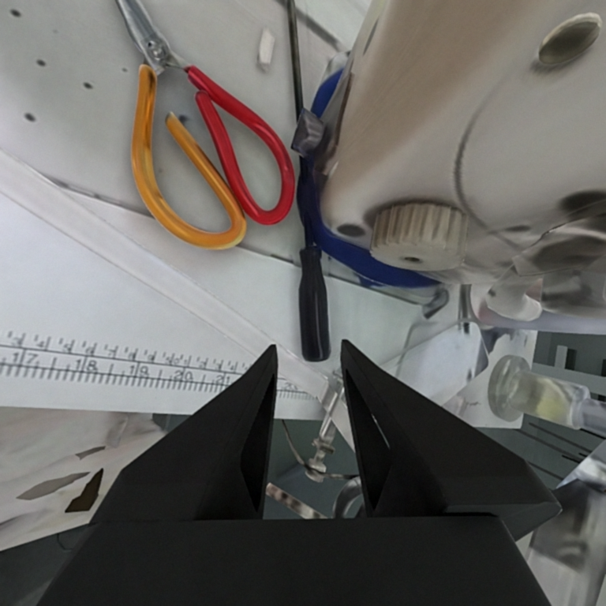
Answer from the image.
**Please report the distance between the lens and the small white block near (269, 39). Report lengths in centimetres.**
Roughly 15.6cm.

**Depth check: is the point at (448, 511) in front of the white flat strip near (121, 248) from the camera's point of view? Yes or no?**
Yes.

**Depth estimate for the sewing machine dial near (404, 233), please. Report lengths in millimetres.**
Its depth is about 95mm.

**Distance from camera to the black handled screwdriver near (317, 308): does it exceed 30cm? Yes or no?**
No.

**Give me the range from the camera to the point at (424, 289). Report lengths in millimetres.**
I'd say 212mm.

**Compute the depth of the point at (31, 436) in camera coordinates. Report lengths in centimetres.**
Around 18.7cm.

